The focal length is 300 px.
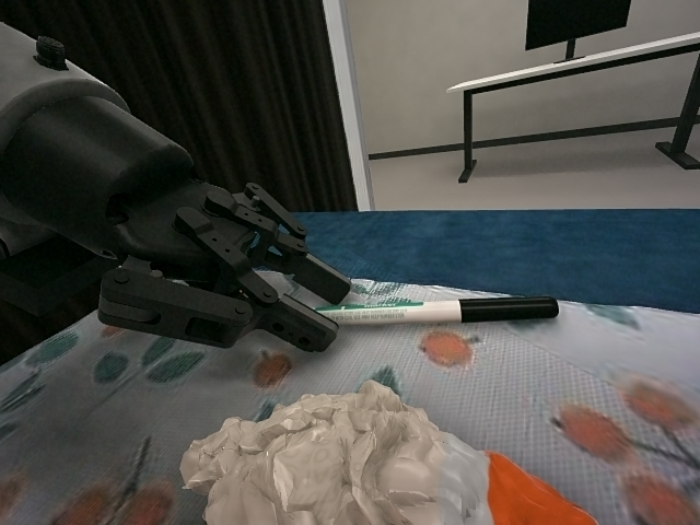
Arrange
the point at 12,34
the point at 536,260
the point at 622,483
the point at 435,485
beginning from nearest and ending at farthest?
the point at 435,485
the point at 622,483
the point at 12,34
the point at 536,260

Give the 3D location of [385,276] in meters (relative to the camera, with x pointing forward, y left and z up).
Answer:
(0.236, -0.028, -0.011)

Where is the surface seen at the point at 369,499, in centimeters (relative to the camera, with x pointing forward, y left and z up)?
(7.4, -0.5, -5.9)

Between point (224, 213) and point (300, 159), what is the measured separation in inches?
18.76

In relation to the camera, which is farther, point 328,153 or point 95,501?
point 328,153

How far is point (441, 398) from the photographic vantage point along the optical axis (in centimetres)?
13.5

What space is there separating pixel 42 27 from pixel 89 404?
545 millimetres

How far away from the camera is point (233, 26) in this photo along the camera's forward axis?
495 millimetres

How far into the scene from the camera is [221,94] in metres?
0.521

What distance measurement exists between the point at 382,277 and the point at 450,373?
0.103m

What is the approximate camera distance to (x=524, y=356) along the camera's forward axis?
0.145m

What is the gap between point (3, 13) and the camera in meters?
0.393

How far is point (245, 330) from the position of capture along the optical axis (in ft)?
0.480

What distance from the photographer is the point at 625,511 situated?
0.091 meters

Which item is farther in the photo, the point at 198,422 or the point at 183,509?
the point at 198,422

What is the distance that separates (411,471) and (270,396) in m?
0.097

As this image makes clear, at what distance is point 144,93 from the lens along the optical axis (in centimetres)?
48.1

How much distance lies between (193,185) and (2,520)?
6.97 inches

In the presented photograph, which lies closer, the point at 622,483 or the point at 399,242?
the point at 622,483

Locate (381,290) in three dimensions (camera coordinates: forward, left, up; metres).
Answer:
(0.216, -0.023, -0.020)

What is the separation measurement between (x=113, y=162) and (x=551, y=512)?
20.0cm

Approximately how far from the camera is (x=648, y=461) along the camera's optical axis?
100 millimetres

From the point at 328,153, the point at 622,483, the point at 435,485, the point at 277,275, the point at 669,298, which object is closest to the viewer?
the point at 435,485
